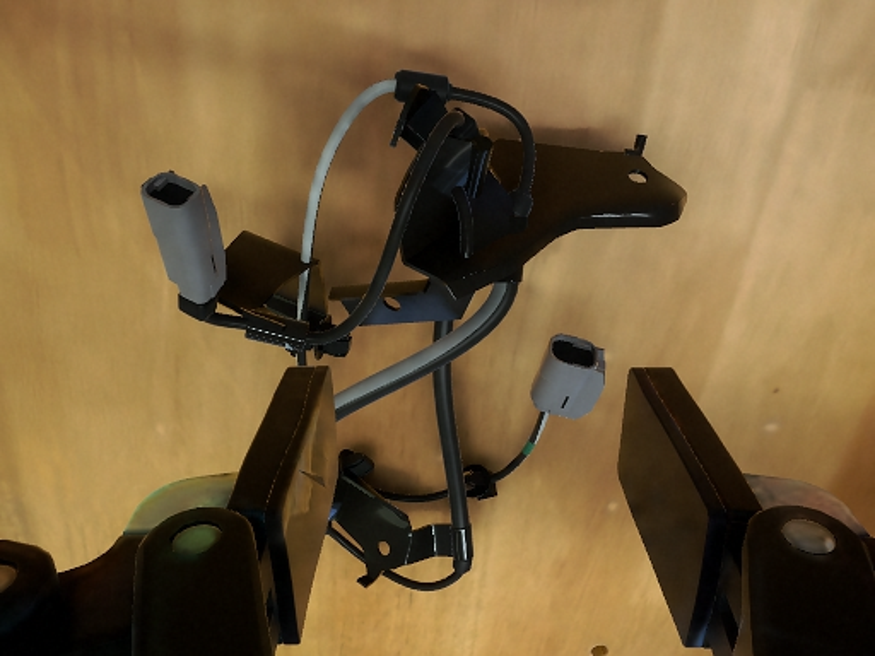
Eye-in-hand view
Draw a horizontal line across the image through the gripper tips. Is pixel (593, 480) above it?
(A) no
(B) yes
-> (A) no
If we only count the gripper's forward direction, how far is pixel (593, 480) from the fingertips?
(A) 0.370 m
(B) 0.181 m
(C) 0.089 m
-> (B) 0.181 m
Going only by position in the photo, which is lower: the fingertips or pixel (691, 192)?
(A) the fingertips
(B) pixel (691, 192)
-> (A) the fingertips
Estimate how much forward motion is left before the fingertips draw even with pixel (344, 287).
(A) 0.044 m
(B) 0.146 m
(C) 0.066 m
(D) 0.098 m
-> (B) 0.146 m
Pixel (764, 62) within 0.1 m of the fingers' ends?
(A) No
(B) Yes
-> (A) No
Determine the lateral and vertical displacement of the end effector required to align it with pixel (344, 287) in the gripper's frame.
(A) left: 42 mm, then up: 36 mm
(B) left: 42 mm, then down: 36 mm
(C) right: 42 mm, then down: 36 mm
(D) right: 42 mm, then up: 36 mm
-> (B) left: 42 mm, then down: 36 mm
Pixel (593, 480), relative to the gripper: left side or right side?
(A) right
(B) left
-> (A) right
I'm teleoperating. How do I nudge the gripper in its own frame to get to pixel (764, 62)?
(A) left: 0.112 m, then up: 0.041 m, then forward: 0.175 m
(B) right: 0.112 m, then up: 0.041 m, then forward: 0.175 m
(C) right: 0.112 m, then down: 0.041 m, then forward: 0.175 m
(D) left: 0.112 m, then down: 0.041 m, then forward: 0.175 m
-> (B) right: 0.112 m, then up: 0.041 m, then forward: 0.175 m
